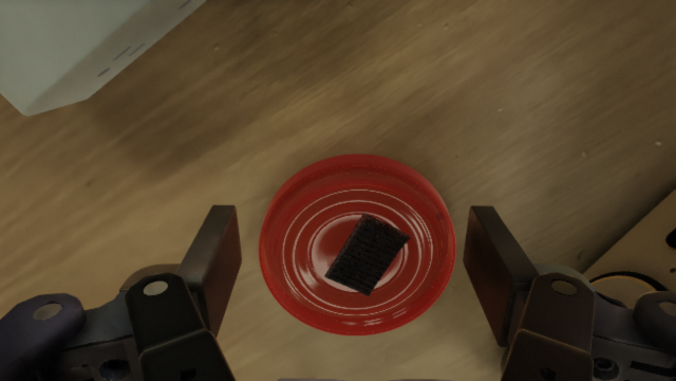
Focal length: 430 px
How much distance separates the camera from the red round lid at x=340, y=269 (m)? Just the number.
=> 0.202
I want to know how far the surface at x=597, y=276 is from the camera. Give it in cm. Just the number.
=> 19.0
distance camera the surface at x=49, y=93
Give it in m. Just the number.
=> 0.128
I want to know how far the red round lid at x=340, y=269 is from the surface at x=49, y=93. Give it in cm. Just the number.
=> 13.2
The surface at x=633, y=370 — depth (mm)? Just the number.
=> 85
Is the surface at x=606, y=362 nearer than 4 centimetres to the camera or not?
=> nope
